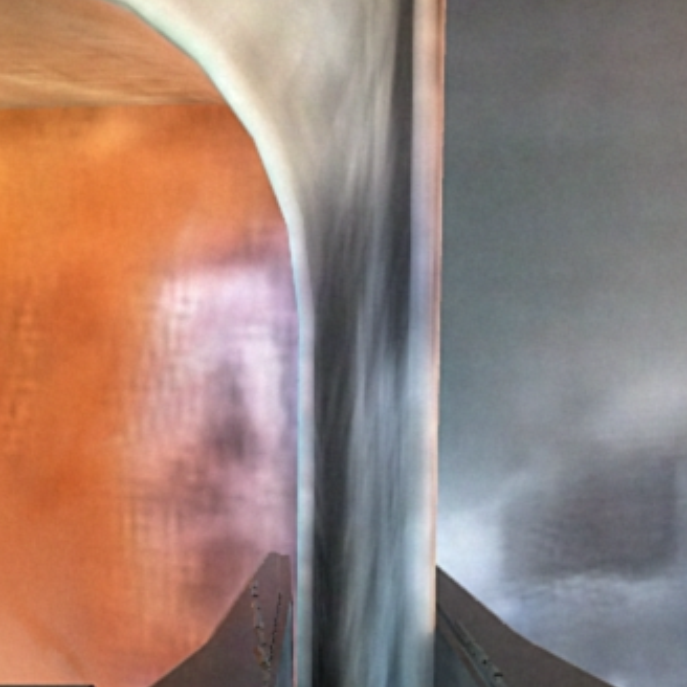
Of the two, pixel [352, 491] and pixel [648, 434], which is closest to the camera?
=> pixel [352, 491]
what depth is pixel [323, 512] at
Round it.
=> approximately 0.09 meters
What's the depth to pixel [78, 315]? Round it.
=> approximately 0.16 meters
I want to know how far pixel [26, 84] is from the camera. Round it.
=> approximately 0.14 meters
